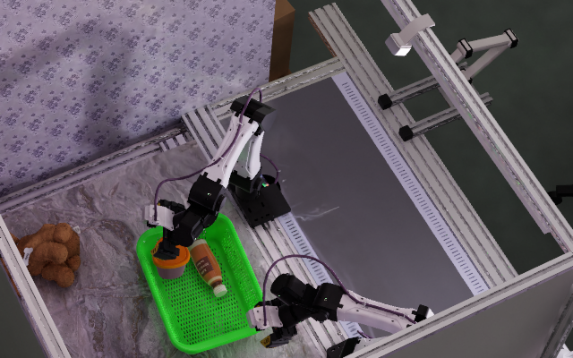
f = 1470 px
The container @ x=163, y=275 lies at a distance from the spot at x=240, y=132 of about 0.5 m.
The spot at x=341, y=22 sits 4.4 m from the camera.
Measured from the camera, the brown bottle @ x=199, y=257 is 3.9 m away.
